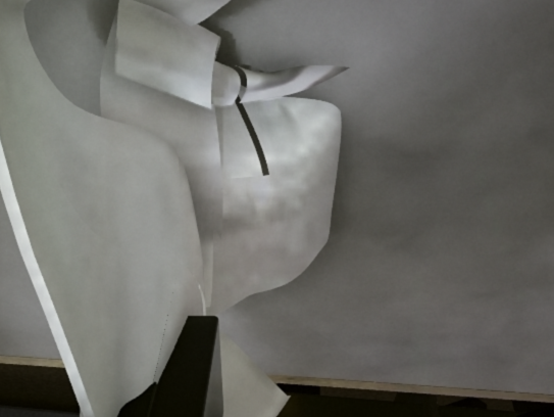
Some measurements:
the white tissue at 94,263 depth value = 89 millimeters.
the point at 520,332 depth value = 230 millimeters.
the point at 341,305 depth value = 222 millimeters.
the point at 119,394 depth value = 76 millimeters.
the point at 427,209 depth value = 180 millimeters.
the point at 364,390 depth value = 1910 millimeters.
